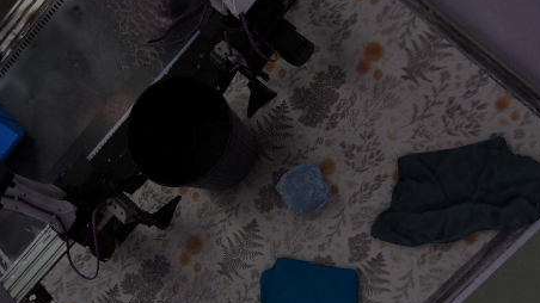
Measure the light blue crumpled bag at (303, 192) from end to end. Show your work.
True size ≈ 11.2 cm
Edge pixels: (294, 167), (312, 213)
Size in pixels = √((312 − 294)² + (213 − 167)²) = 49 px
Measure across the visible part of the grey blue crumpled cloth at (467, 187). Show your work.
True size ≈ 18.4 cm
Edge pixels: (459, 146), (476, 231)
Size in pixels = √((476 − 459)² + (231 − 146)²) = 87 px
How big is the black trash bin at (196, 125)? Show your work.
True size ≈ 23.3 cm
Edge pixels: (142, 174), (229, 107)
Size in pixels = √((229 − 142)² + (174 − 107)²) = 110 px
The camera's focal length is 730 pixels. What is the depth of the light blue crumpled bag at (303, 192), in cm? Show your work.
Depth = focal length × true size ÷ size in pixels = 730 × 11.2 ÷ 49 = 166.9 cm
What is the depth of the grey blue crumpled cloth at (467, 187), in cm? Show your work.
Depth = focal length × true size ÷ size in pixels = 730 × 18.4 ÷ 87 = 154.4 cm
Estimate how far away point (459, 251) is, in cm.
156.9
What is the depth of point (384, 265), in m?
1.621
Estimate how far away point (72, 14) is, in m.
1.948
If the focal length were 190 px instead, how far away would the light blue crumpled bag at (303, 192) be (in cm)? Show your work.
Depth = focal length × true size ÷ size in pixels = 190 × 11.2 ÷ 49 = 43.4 cm
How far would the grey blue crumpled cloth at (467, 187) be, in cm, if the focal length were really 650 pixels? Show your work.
Depth = focal length × true size ÷ size in pixels = 650 × 18.4 ÷ 87 = 137.5 cm
